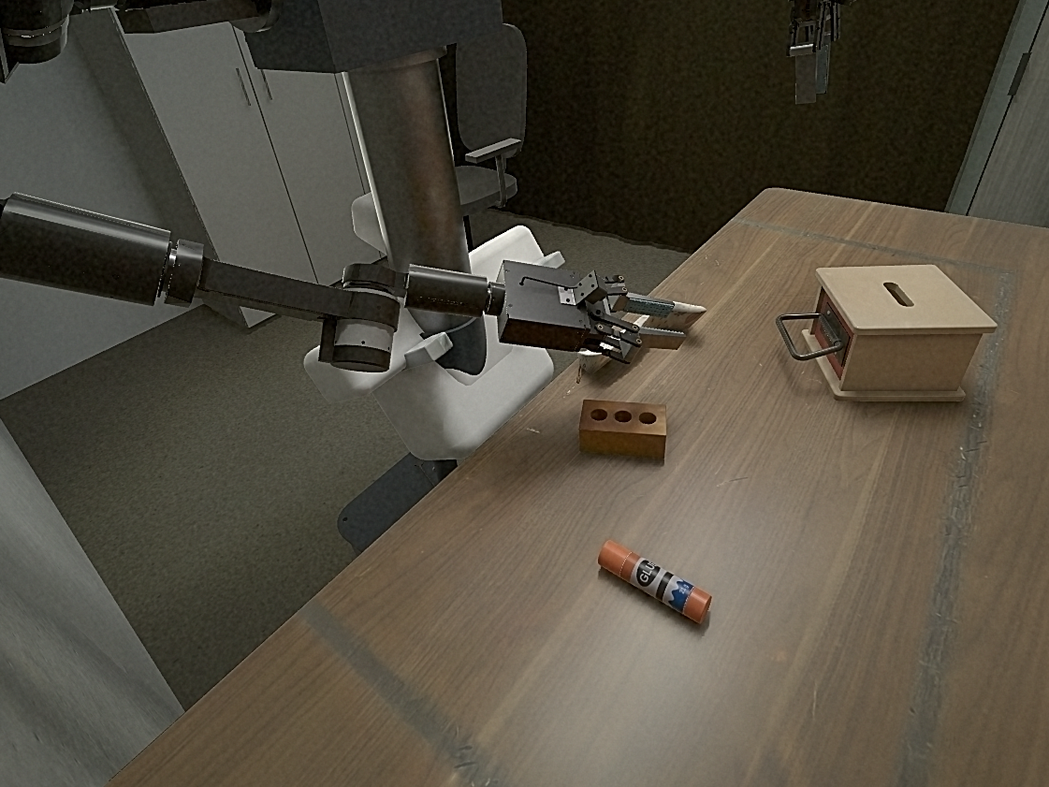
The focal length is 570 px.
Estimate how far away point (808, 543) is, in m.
0.561
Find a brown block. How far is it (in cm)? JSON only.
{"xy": [602, 426], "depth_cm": 66.6}
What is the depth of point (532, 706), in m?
0.464
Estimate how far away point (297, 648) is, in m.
0.522
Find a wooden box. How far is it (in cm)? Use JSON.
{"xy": [948, 335], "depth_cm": 65.6}
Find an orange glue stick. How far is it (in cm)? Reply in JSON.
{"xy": [697, 598], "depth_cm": 49.9}
